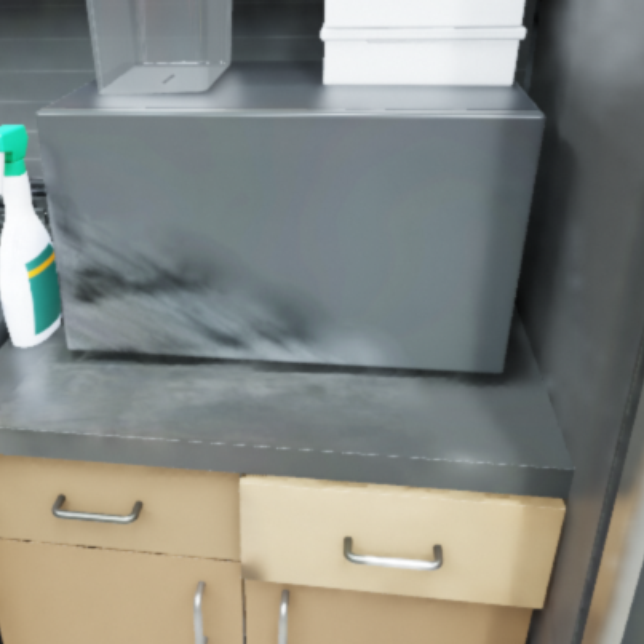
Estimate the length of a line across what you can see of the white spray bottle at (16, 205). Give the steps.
Actual span ≈ 28.3 cm
Edge pixels: (5, 124), (37, 343)
Span in pixels = √((37 − 5)² + (343 − 124)²) = 221 px
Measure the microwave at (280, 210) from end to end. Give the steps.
Actual span ≈ 53.9 cm
Edge pixels: (46, 197), (527, 224)
Span in pixels = √((527 − 46)² + (224 − 197)²) = 482 px
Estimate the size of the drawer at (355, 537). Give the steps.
Actual span ≈ 34.1 cm
Edge pixels: (239, 529), (554, 553)
Span in pixels = √((554 − 239)² + (553 − 529)²) = 316 px
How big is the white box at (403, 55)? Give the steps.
Actual span ≈ 21.9 cm
Edge pixels: (324, 55), (515, 56)
Span in pixels = √((515 − 324)² + (56 − 55)²) = 191 px
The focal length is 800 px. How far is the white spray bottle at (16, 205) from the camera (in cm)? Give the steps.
Distance = focal length × actual span ÷ span in pixels = 800 × 28.3 ÷ 221 = 102.4 cm
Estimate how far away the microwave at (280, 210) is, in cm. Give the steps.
Distance = focal length × actual span ÷ span in pixels = 800 × 53.9 ÷ 482 = 89.5 cm
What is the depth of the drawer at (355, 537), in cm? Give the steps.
Distance = focal length × actual span ÷ span in pixels = 800 × 34.1 ÷ 316 = 86.3 cm
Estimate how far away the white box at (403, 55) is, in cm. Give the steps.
Distance = focal length × actual span ÷ span in pixels = 800 × 21.9 ÷ 191 = 91.7 cm
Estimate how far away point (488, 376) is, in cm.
98.3
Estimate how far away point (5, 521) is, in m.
1.017
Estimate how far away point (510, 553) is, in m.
0.870
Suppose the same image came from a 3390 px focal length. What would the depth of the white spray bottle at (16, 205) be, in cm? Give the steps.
Distance = focal length × actual span ÷ span in pixels = 3390 × 28.3 ÷ 221 = 434.1 cm
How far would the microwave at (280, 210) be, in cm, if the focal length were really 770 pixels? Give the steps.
Distance = focal length × actual span ÷ span in pixels = 770 × 53.9 ÷ 482 = 86.1 cm
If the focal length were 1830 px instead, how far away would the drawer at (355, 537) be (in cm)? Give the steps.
Distance = focal length × actual span ÷ span in pixels = 1830 × 34.1 ÷ 316 = 197.5 cm
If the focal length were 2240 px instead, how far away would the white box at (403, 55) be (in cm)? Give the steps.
Distance = focal length × actual span ÷ span in pixels = 2240 × 21.9 ÷ 191 = 256.8 cm
